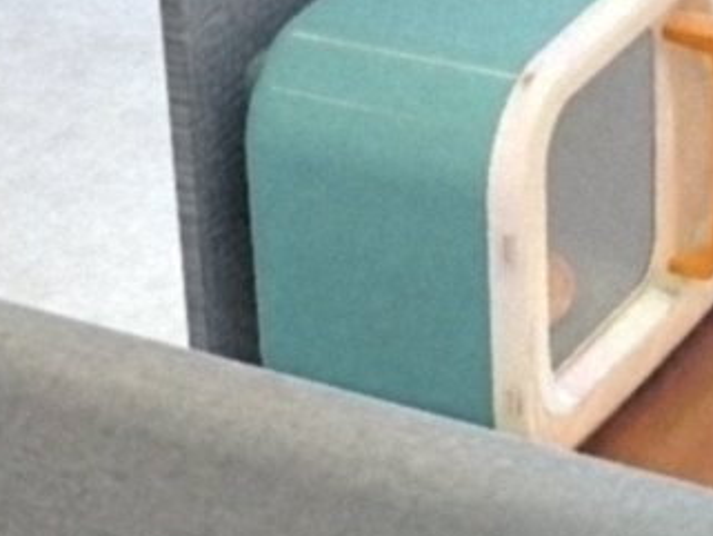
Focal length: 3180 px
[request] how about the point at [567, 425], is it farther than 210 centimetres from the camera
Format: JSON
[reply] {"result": false}
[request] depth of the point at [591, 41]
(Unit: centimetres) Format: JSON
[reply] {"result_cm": 102.9}
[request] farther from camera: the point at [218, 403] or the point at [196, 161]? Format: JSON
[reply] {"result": "point at [196, 161]"}
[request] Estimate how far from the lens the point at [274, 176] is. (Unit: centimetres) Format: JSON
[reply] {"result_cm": 104.5}
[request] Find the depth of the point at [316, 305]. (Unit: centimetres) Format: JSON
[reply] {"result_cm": 106.0}
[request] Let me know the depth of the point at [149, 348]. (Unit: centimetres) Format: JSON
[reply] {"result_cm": 94.3}
